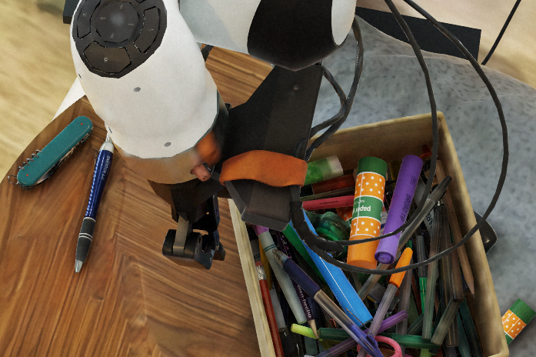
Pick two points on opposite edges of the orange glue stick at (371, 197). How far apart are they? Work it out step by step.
Real size ≈ 2.6 cm
Opposite edges: (354, 196), (383, 199)
Apparent size = √((383 − 354)² + (199 − 196)²) = 29 px
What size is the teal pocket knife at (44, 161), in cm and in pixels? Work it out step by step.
Real size ≈ 9.2 cm
Opposite edges: (19, 185), (90, 120)
Apparent size = √((90 − 19)² + (185 − 120)²) = 96 px
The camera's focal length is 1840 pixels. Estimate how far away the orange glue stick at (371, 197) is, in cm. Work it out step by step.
Depth = focal length × real size / apparent size = 1840 × 2.6 / 29 = 165.0 cm
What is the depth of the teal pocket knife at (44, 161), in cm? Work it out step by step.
Depth = focal length × real size / apparent size = 1840 × 9.2 / 96 = 176.3 cm
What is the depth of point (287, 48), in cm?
130.2
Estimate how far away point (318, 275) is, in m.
1.649
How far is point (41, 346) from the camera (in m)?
1.690
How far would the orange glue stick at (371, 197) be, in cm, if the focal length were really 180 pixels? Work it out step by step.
Depth = focal length × real size / apparent size = 180 × 2.6 / 29 = 16.1 cm
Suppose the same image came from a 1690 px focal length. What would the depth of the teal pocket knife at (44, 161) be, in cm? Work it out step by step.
Depth = focal length × real size / apparent size = 1690 × 9.2 / 96 = 162.0 cm
